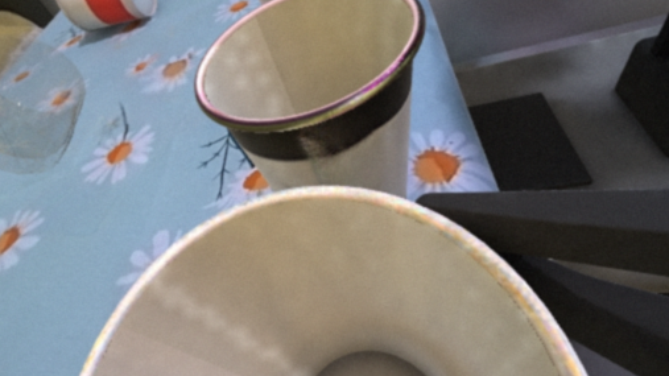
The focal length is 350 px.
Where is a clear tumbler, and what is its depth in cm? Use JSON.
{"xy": [33, 108], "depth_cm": 26.4}
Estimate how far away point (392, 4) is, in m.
0.117
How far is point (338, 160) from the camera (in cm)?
10.9
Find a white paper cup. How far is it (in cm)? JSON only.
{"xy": [314, 46], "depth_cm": 14.8}
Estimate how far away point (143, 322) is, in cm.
7.1
